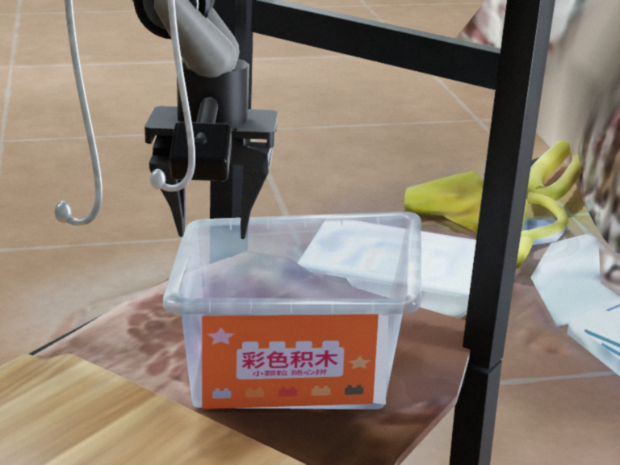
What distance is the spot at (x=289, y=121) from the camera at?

113.9in

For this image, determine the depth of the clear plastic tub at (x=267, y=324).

36.0in

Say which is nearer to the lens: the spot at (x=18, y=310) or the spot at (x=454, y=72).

the spot at (x=454, y=72)

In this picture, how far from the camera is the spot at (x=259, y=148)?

35.3in

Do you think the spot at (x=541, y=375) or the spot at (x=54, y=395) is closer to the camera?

the spot at (x=54, y=395)

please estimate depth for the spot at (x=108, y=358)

40.4in

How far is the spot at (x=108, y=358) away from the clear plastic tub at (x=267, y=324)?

7.5in

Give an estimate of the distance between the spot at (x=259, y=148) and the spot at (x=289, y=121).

79.1in

